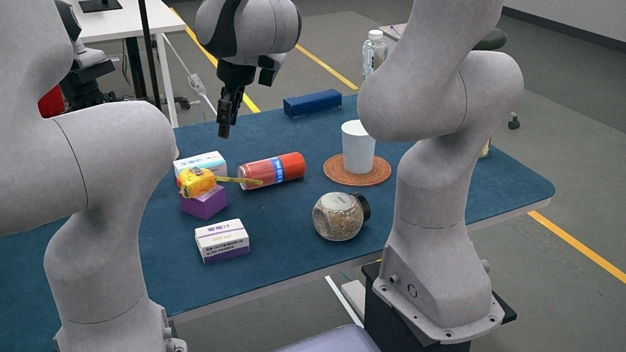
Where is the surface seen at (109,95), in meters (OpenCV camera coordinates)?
(-0.458, -0.182, 1.260)

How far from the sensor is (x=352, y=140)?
1230 millimetres

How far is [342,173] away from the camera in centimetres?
127.9

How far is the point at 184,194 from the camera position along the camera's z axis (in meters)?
1.108

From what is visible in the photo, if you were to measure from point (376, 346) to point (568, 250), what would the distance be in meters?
1.650

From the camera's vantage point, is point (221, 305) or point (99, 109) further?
point (221, 305)

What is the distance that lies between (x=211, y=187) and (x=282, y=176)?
168mm

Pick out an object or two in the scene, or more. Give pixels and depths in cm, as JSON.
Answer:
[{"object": "yellow tape measure", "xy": [188, 185], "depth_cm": 109.6}, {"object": "clear jar", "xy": [343, 220], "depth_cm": 103.1}, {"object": "white cup", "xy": [355, 143], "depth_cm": 123.1}, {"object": "dark blue box", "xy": [326, 105], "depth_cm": 157.3}, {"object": "brown woven round coaster", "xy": [338, 170], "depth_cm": 128.8}]

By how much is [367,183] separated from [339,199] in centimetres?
19.0

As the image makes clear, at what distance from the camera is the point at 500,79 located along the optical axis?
0.771 metres

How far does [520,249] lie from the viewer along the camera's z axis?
2196 millimetres

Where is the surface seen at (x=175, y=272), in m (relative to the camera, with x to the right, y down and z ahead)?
(-0.243, 0.172, 0.991)

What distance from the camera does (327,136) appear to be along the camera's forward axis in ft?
4.784

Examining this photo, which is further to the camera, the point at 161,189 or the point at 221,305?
the point at 161,189

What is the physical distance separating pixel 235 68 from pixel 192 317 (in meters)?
0.457

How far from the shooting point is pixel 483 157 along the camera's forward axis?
1.344m

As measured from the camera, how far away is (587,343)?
69.91 inches

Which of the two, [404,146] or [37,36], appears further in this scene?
[404,146]
